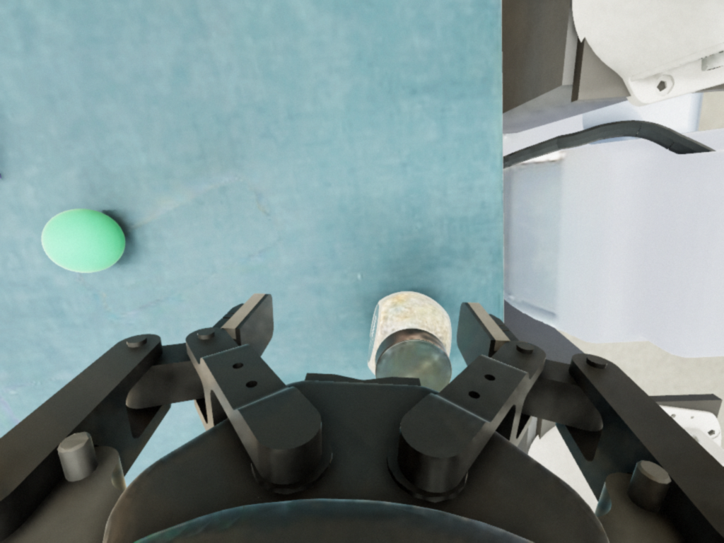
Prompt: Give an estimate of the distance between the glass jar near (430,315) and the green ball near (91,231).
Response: around 32.6 cm

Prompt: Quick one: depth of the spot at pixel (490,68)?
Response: around 29.9 cm

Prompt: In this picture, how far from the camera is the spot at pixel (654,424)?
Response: around 7.2 cm

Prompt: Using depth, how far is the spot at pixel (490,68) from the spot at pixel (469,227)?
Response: around 14.6 cm

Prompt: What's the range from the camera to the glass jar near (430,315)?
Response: around 29.7 cm

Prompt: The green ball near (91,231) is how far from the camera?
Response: around 30.5 cm

